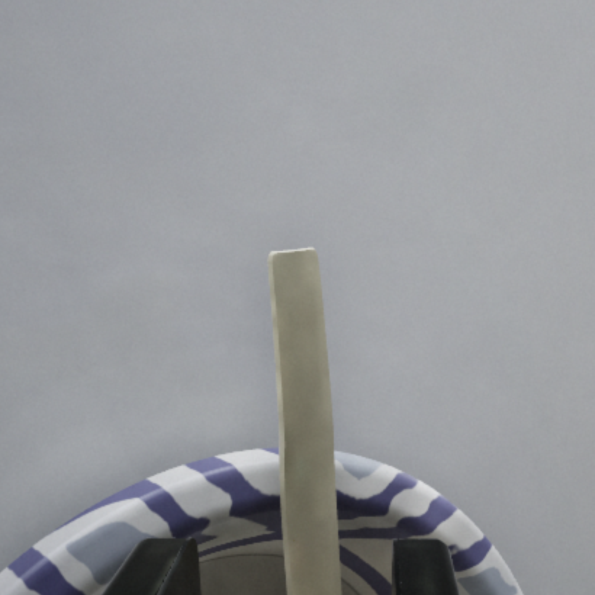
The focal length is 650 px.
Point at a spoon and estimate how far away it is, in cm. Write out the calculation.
Location: (305, 508)
Opposite edges: (278, 460), (333, 458)
Span in the image = √((333 - 278)² + (460 - 458)²) = 55 px
Actual span ≈ 1.1 cm
Depth = focal length × actual span / span in the image = 650 × 1.1 / 55 = 13.0 cm
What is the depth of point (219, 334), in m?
0.161
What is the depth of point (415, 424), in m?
0.191
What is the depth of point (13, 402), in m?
0.135
